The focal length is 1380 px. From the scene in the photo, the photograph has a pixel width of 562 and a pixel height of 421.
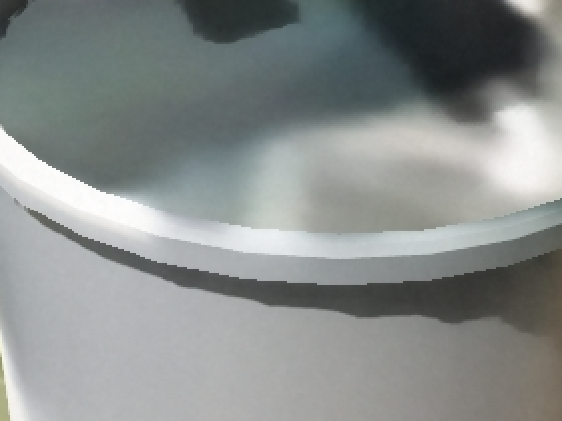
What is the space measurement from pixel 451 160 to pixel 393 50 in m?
0.034

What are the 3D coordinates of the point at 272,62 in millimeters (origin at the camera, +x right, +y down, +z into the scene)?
(-1, -24, 223)

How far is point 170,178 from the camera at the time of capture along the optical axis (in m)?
0.195

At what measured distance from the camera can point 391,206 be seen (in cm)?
19.0

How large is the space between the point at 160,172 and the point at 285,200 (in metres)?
0.019

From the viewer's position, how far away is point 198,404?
0.195m

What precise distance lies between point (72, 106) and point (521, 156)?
0.068 m

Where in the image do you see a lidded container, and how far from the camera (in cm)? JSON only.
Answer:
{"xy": [274, 264], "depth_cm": 17.3}

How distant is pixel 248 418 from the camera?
0.193 m

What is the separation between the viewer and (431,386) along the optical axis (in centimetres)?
19.1

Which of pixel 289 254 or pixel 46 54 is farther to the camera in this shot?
pixel 46 54

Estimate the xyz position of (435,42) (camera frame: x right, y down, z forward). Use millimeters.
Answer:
(26, -28, 230)

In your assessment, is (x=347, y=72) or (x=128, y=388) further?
(x=347, y=72)

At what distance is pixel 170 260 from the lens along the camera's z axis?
0.581 feet

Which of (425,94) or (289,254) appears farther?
(425,94)

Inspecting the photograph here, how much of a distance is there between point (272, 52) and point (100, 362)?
6.0cm

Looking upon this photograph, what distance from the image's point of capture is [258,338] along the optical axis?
0.606 feet

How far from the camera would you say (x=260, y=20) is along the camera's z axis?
0.236 meters
